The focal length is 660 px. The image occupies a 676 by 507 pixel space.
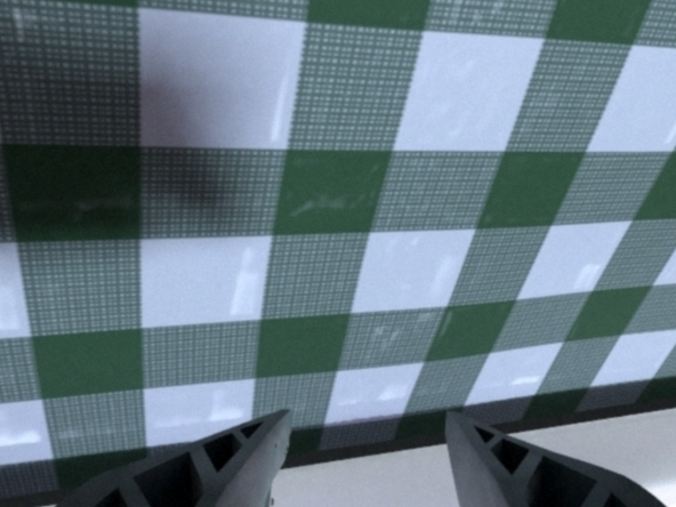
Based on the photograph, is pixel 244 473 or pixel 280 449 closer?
pixel 244 473

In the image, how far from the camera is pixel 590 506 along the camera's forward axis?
0.232ft

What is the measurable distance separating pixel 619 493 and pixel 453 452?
0.120 feet

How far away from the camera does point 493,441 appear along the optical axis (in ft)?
0.308

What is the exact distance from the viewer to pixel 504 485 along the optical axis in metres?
0.075

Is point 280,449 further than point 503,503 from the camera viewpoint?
Yes

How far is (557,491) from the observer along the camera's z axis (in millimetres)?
84

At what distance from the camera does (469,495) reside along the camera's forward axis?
9.2 centimetres

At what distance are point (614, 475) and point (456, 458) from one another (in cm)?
3.3

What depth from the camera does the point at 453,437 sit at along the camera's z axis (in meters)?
0.107

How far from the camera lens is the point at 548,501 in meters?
0.086

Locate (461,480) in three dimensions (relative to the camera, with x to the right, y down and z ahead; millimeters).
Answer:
(19, 35, 99)

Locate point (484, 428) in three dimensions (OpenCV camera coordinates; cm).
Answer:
(2.3, 2.8, 10.1)

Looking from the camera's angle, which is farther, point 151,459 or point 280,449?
point 280,449

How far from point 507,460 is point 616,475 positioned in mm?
22

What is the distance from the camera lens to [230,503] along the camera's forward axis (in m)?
0.077

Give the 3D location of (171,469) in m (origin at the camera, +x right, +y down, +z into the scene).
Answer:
(-0.021, 0.028, 0.086)

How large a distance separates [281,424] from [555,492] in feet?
0.142

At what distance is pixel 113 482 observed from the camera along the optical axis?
7.7 centimetres
